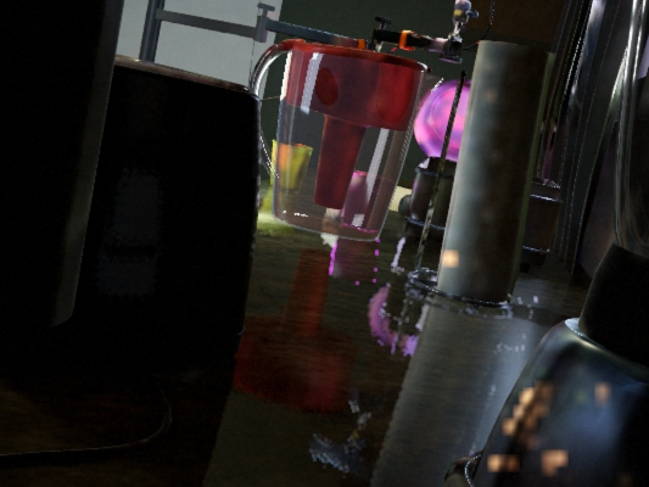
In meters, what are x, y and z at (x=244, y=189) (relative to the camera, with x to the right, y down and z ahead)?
(-0.052, -0.035, 0.515)

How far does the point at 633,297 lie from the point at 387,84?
847 mm

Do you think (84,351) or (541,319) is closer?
(84,351)

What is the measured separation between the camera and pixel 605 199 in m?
1.31

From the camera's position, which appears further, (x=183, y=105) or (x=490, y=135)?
(x=490, y=135)

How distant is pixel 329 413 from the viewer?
0.50 meters

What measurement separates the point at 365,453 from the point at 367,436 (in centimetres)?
2.4

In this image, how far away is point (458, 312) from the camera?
0.84 meters

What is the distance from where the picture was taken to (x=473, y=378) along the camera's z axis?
630 millimetres

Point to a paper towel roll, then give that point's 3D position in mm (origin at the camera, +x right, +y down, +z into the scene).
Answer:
(497, 128), at (188, -125, 860)

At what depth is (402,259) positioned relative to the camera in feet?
3.50

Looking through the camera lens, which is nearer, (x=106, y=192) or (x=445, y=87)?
(x=106, y=192)

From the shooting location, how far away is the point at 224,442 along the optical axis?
42.6 centimetres

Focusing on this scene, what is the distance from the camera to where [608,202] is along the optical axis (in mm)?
1284

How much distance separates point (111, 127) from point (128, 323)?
0.12m

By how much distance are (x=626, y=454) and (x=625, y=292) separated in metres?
0.05

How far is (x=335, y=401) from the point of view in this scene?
519mm

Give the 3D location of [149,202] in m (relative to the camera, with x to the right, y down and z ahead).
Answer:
(-0.105, -0.025, 0.477)
